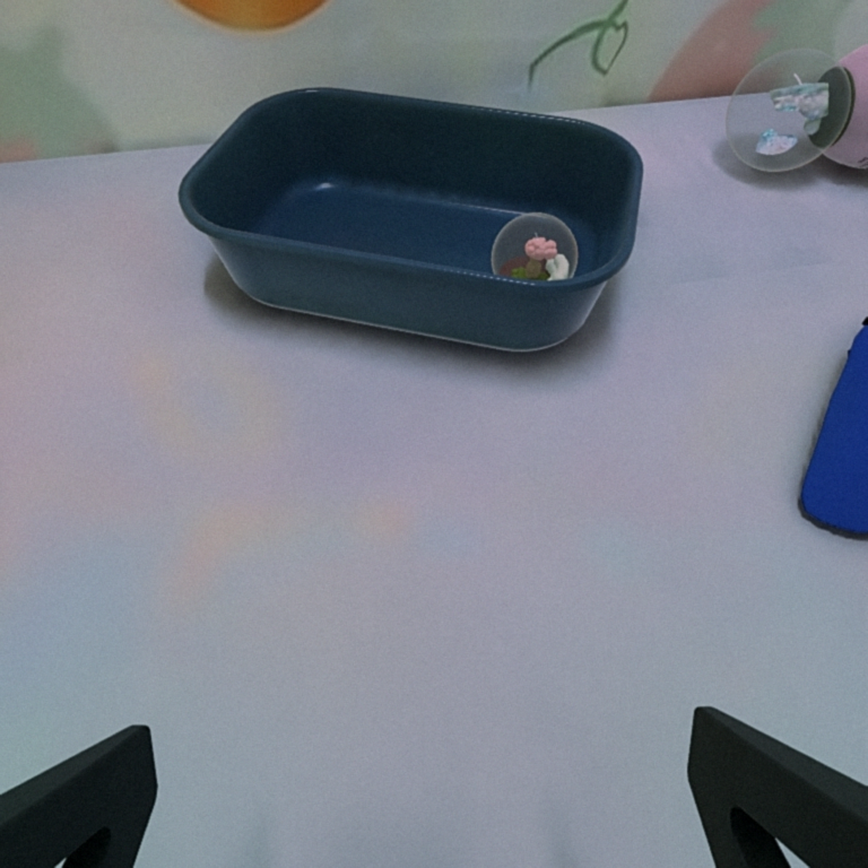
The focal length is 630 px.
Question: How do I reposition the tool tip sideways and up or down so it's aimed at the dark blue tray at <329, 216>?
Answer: Left 6.9 cm / up 11.3 cm.

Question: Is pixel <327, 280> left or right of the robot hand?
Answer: Left.

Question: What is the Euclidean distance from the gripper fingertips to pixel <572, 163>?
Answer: 38.3 cm.

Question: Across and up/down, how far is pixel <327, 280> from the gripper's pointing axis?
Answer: Left 5.5 cm / up 7.2 cm.

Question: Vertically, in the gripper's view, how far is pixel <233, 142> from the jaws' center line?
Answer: Up 15.2 cm.

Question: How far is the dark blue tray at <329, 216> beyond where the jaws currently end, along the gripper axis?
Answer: 36.3 cm.

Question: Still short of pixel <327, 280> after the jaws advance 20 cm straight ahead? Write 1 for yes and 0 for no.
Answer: 1

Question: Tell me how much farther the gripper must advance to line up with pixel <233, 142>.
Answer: 32.5 cm.

